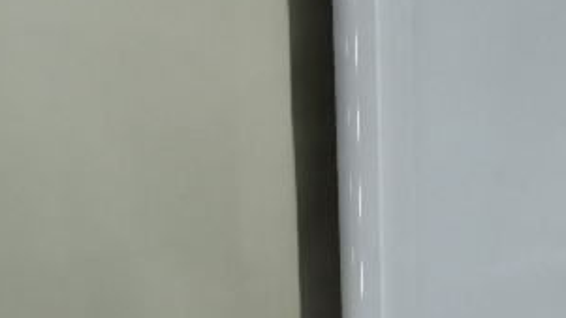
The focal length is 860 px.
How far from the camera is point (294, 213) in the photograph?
15.0 cm

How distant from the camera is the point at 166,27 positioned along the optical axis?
135 mm

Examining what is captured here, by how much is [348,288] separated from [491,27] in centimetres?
5.9

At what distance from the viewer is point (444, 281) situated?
0.17 m

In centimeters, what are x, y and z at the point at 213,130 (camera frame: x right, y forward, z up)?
(-1.1, 14.1, 0.5)

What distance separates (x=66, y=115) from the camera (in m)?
0.13

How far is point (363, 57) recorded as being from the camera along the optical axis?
137mm

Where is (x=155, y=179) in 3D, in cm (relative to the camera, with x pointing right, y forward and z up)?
(-2.0, 13.7, -0.3)

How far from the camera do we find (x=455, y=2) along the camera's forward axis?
159 millimetres

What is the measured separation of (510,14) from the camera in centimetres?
16.6

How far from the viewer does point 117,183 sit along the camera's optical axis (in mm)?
134

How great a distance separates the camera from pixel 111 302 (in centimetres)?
13.6

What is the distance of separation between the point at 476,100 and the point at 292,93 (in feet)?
0.13

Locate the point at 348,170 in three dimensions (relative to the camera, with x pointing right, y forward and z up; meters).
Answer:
(0.011, 0.139, -0.002)
